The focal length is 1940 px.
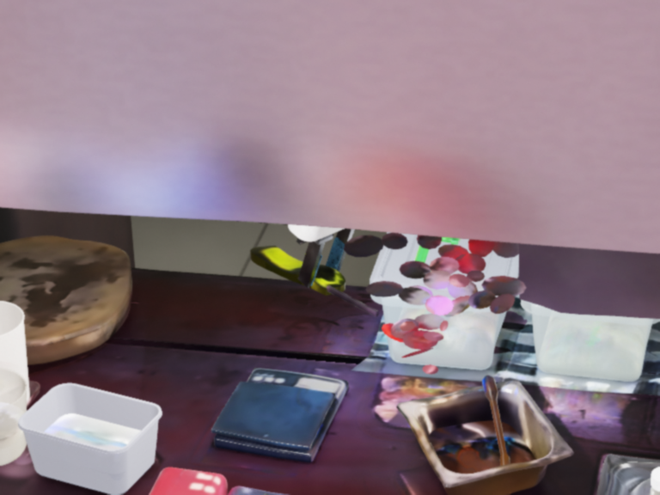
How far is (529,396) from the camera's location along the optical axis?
2386mm

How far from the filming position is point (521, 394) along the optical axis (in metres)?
2.392

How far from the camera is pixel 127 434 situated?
2378mm

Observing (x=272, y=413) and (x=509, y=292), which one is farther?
(x=272, y=413)

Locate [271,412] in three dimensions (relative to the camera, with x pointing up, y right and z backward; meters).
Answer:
(-0.206, -0.073, -2.431)

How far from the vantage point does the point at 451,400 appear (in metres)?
2.391

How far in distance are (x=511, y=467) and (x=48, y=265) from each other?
2.730 ft

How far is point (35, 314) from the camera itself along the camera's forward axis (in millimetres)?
2644

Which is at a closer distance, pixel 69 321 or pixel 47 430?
pixel 47 430

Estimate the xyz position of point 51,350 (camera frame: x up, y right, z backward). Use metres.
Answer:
(-0.137, -0.371, -2.587)

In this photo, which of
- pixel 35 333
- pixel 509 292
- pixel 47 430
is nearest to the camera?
pixel 509 292

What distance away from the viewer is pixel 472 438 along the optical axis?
2385 mm

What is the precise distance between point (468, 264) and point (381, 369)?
2.212ft

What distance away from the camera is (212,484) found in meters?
2.206

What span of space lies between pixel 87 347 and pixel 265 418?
1.062 ft

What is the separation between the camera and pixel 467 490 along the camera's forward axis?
2.271 meters

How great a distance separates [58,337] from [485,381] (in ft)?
1.934
